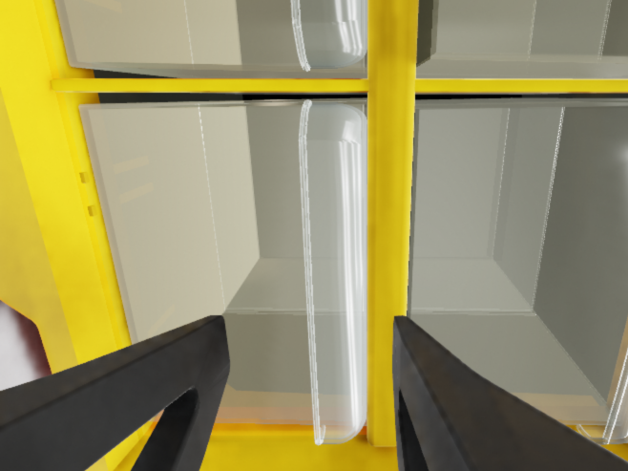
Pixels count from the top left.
Input: If I wanted my jaws lined up with the spot at column 86, row 73, how far would I slide sideways?
[a] 6.8 cm right [b] 6.8 cm left
Output: [b]
Input: gripper to the spot at column 615, row 85 move?? left right up down fwd back
[a] 7.7 cm left; 5.4 cm up; 3.3 cm forward [b] 7.7 cm right; 5.4 cm up; 3.3 cm forward [c] 7.7 cm left; 5.4 cm down; 3.3 cm forward [d] 7.7 cm right; 5.4 cm down; 3.3 cm forward
Output: [b]
Input: Tell me whether the hand should shift up or down, as the wrist camera sees it, to point at the spot at column 26, row 347.
[a] up [b] down
Output: [b]
Input: I want to know how far the spot at column 26, row 347 is from the camera.
[a] 4.1 cm [b] 11.4 cm [c] 6.8 cm [d] 2.4 cm
Output: [b]
Input: If the gripper were to line up with the spot at column 26, row 347, would it shift left or right?
[a] left [b] right
Output: [a]
Input: What is the up/down distance the TCP must travel in the tool frame to align with the spot at column 86, row 73?
[a] 5.8 cm down [b] 5.8 cm up
Output: [b]
